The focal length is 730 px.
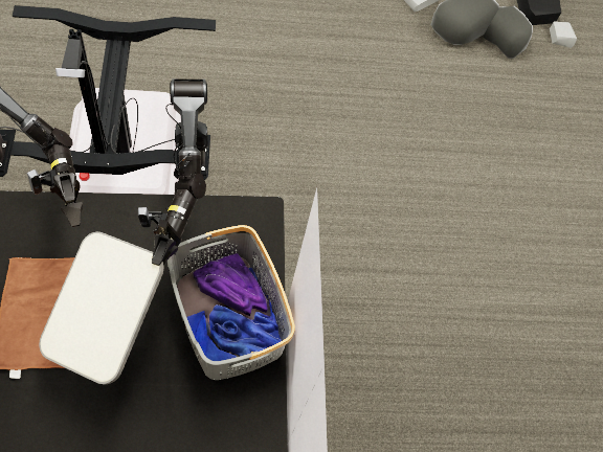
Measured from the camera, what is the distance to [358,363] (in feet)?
9.457

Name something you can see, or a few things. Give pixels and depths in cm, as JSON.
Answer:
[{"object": "box lid", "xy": [95, 340], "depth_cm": 182.1}, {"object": "blue towel", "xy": [259, 337], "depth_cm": 200.8}, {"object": "purple towel", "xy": [224, 275], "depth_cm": 207.5}, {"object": "grey laundry basket", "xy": [246, 239], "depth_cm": 208.4}]

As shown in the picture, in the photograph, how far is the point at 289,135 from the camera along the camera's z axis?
3.365 metres

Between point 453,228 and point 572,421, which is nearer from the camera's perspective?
point 572,421

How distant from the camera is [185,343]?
2.068 meters

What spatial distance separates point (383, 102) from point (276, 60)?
22.05 inches

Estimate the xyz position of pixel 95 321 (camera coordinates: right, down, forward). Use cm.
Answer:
(-51.5, 24.0, 183.4)

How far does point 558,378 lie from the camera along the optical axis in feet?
9.668

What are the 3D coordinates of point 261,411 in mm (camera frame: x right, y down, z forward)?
(-110, 508, 2000)

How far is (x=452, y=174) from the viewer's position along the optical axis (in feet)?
11.039

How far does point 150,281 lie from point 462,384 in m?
1.552

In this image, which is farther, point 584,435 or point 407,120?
point 407,120

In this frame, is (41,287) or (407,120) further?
(407,120)

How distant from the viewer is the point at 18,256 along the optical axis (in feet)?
7.006

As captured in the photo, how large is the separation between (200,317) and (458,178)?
5.646ft

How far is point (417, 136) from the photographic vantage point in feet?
11.301

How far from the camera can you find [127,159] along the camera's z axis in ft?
7.697

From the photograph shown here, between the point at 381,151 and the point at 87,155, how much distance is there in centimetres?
148.0
